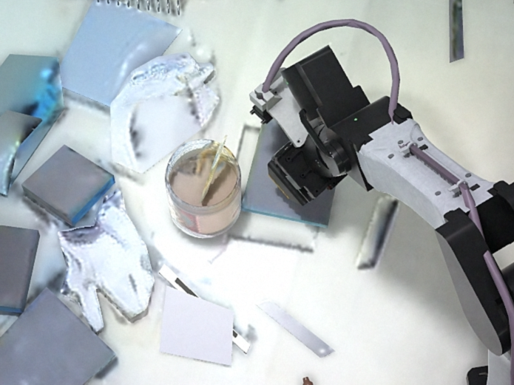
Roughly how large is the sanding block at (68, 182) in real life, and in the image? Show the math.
Physical span ~ 7.2 cm
Edge pixels: (45, 207), (90, 160)
Span in the image = sqrt((90 - 45)**2 + (207 - 160)**2) = 65 px
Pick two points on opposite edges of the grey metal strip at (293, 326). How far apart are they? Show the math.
Physical span ~ 9.3 cm
Edge pixels: (261, 301), (328, 354)
Span in the image = sqrt((328 - 261)**2 + (354 - 301)**2) = 85 px
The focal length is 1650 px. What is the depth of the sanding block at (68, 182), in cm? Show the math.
Distance = focal length * physical span / span in the image = 1650 * 7.2 / 65 = 182.8 cm
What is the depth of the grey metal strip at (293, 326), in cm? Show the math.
Distance = focal length * physical span / span in the image = 1650 * 9.3 / 85 = 180.5 cm
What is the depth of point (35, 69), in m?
1.890
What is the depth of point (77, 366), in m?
1.774
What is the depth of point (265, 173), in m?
1.849
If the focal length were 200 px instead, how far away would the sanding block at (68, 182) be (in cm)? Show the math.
Distance = focal length * physical span / span in the image = 200 * 7.2 / 65 = 22.2 cm
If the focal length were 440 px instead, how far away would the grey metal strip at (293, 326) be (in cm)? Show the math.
Distance = focal length * physical span / span in the image = 440 * 9.3 / 85 = 48.1 cm
